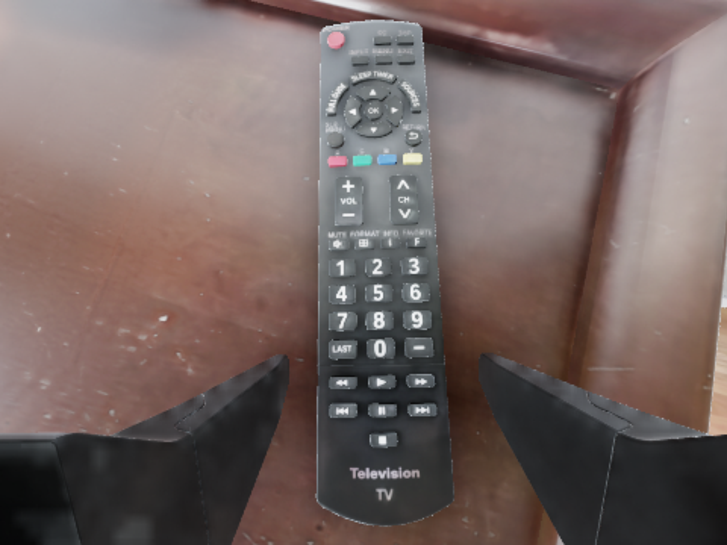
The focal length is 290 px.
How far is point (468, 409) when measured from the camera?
0.13m

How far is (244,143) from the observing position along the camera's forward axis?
0.16 meters

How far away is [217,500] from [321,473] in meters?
0.05

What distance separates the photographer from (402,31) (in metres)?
0.14

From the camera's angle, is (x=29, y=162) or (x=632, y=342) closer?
(x=632, y=342)

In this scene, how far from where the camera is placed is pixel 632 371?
4.52 inches

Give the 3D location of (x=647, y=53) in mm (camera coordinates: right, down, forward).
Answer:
(139, -108, 146)

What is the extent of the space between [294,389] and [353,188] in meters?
0.09

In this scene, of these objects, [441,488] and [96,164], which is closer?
[441,488]

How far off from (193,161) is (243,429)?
142 mm

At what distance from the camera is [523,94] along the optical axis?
0.16m

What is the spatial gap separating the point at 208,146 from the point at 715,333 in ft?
0.77

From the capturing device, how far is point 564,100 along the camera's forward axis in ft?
0.52

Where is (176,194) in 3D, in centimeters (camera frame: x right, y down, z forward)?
(-9.9, -4.1, 15.1)

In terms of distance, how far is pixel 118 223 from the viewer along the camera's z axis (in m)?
0.15

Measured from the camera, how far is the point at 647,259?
4.84 inches

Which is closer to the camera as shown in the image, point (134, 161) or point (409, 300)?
point (409, 300)
